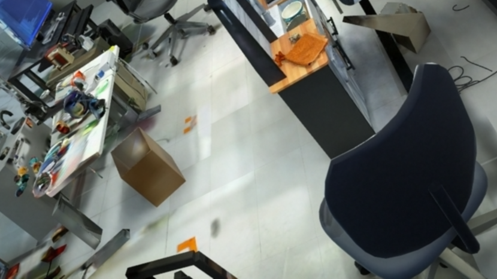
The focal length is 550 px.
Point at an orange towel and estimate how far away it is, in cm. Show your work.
Pixel: (301, 52)
Endpoints: (294, 63), (319, 35)
Size in pixels = √((319 − 294)² + (63 − 35)²) = 38 px
Real size ≈ 17.6 cm
Depth = focal length × real size / size in pixels = 550 × 17.6 / 38 = 254.7 cm
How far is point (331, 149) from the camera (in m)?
2.703
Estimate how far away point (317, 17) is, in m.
2.881
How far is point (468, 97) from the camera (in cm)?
254.2
